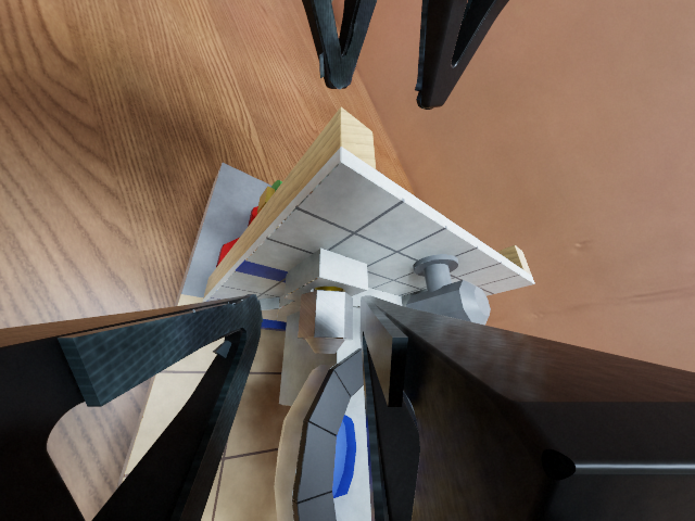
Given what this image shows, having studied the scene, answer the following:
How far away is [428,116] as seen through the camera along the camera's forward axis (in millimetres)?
532

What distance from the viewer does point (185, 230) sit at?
232mm

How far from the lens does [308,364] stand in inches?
5.65

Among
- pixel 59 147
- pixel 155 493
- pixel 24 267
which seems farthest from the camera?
pixel 59 147

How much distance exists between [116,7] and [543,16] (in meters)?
0.59

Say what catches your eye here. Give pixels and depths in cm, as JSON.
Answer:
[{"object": "wall", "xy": [424, 255], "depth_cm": 11.6}]

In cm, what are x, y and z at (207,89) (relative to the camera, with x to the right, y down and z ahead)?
(-17.7, -21.6, 30.6)

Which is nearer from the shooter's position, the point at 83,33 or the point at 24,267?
the point at 24,267

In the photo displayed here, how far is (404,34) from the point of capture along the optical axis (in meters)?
0.53

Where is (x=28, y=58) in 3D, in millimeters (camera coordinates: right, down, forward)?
(-265, -169, 202)

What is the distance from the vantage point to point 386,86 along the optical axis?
1.919 feet

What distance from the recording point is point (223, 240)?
8.53 inches

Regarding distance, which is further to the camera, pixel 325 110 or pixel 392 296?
pixel 325 110

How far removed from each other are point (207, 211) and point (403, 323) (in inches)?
9.09

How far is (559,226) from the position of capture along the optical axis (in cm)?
41.8

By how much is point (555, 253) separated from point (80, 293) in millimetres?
616

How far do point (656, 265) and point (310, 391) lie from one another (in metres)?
0.53

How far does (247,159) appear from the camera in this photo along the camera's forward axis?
1.008 ft
